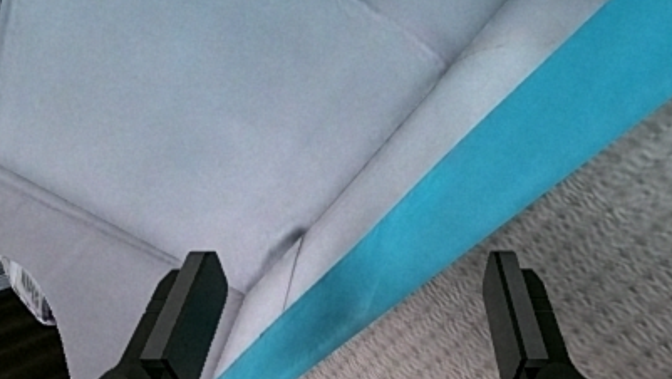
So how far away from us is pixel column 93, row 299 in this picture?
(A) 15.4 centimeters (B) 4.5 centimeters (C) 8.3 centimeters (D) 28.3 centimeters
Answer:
D
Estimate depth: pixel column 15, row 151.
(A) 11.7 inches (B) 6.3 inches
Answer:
A
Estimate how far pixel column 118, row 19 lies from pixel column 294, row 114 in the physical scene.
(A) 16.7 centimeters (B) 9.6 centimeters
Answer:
B
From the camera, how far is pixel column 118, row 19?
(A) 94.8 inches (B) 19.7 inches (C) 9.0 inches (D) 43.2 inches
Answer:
C
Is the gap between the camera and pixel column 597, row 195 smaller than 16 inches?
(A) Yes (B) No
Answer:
A
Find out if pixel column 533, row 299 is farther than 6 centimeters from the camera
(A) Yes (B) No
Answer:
A
